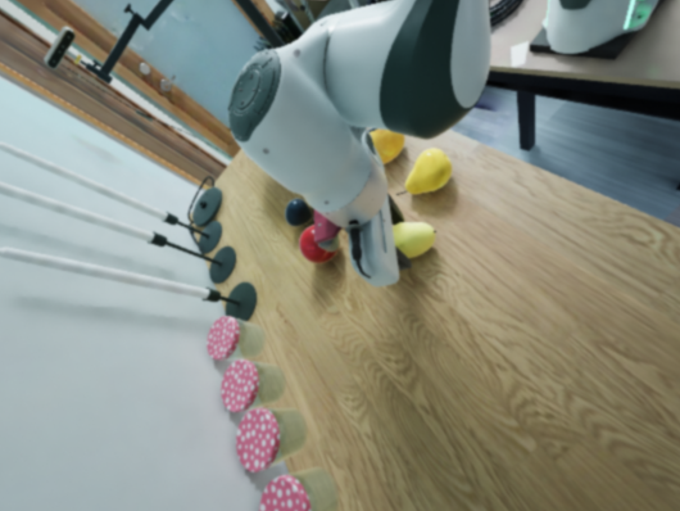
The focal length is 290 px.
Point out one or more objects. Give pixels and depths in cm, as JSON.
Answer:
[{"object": "dark candle holder", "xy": [245, 293], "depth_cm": 70.7}, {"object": "yellow pear", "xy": [439, 170], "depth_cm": 47.6}, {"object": "white candle", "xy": [84, 268], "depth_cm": 45.1}]

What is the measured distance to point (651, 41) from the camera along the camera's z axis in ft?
1.810

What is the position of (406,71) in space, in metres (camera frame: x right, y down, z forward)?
(0.045, -0.126, 0.194)

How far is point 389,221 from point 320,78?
20.2 centimetres

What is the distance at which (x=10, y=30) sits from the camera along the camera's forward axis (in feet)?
4.005

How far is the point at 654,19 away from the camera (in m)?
0.560

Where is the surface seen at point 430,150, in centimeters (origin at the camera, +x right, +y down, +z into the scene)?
(15.4, -17.9, 48.9)

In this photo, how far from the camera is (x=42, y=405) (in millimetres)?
334

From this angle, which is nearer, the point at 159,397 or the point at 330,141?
the point at 330,141

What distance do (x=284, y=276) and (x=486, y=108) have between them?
56.03 inches

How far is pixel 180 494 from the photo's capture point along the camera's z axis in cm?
36.5

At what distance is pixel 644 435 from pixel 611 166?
3.900 ft

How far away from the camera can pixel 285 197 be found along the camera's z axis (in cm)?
75.7

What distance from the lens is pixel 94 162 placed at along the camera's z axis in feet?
2.806

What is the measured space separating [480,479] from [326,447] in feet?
0.769

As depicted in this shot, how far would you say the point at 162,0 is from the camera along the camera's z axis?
798 millimetres

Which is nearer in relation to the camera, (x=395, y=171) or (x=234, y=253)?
(x=395, y=171)

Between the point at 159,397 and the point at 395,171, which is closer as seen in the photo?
the point at 159,397
